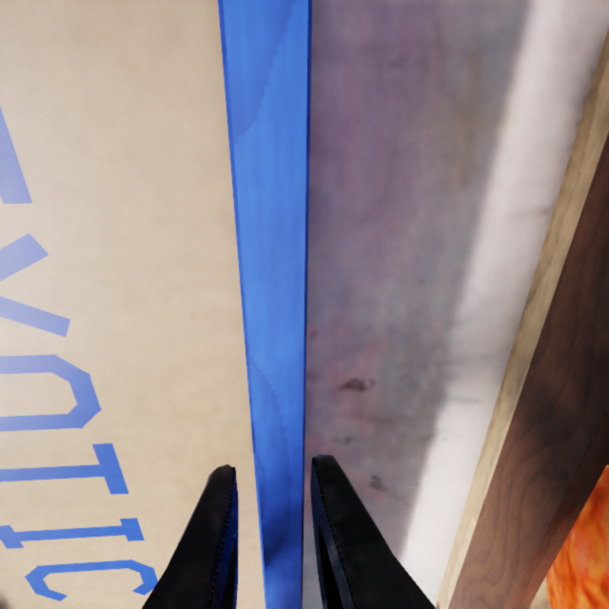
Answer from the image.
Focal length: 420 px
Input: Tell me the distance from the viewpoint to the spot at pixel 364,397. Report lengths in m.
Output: It's about 0.112m away.
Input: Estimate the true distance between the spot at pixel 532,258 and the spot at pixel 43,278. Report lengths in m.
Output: About 0.100m, straight-line.
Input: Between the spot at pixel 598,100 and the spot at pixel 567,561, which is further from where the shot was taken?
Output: The spot at pixel 567,561 is deeper.
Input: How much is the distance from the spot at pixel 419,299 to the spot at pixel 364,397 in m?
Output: It's about 0.031m.
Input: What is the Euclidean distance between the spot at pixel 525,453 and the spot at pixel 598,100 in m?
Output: About 0.077m.
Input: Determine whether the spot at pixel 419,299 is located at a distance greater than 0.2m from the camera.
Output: no
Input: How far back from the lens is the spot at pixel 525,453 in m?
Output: Estimated at 0.102m.
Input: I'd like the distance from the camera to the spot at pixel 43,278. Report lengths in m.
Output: Depth: 0.079m.
